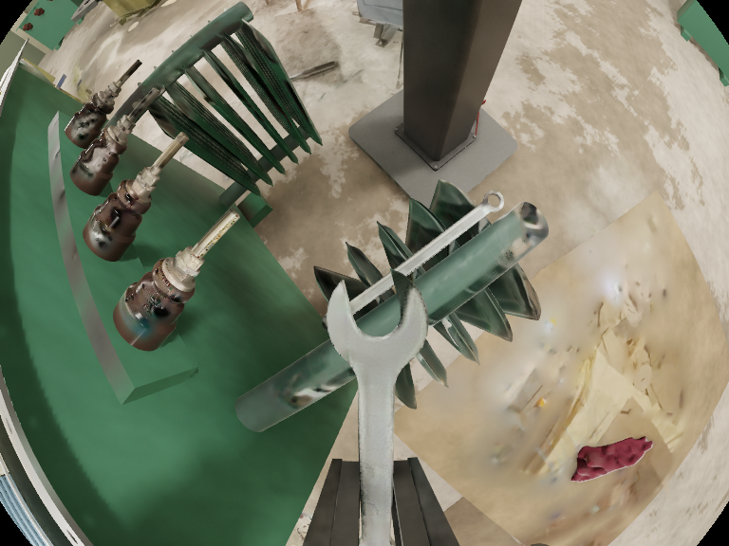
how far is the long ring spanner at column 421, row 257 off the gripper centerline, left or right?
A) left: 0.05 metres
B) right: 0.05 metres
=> B
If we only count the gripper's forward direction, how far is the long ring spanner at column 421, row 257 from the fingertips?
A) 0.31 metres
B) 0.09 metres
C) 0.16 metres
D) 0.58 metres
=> C
